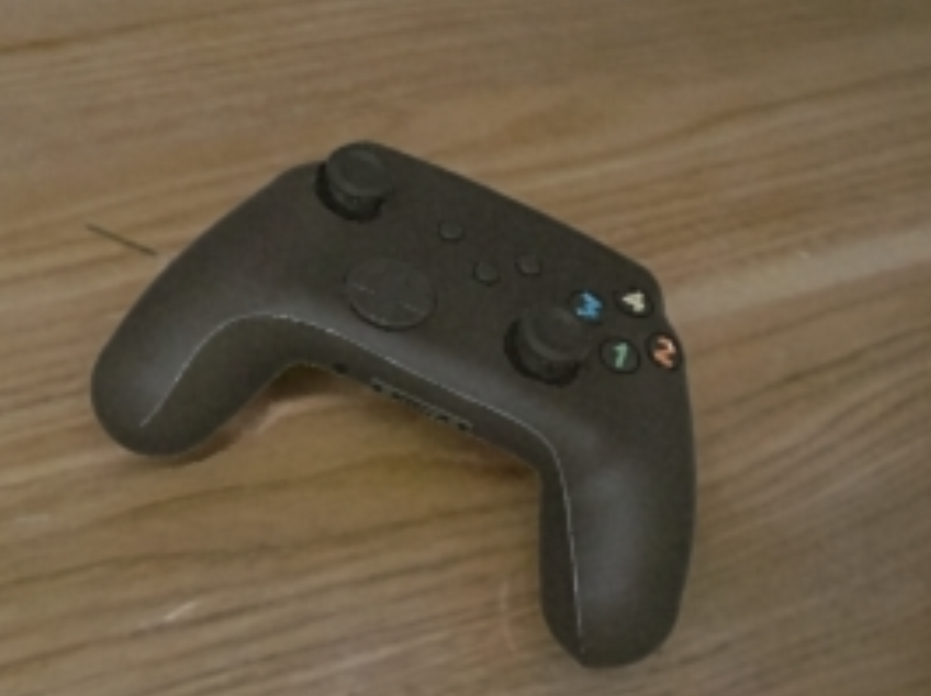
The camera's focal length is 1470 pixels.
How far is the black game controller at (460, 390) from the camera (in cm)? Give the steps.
Actual size ≈ 14.1 cm
Edges: (176, 255), (695, 502)
Apparent size = sqrt((695 - 176)^2 + (502 - 255)^2) = 575 px
Depth = focal length * actual size / apparent size = 1470 * 14.1 / 575 = 36.0 cm
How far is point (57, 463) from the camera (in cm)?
36.7
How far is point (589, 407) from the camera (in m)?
0.360
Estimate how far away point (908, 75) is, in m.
0.530
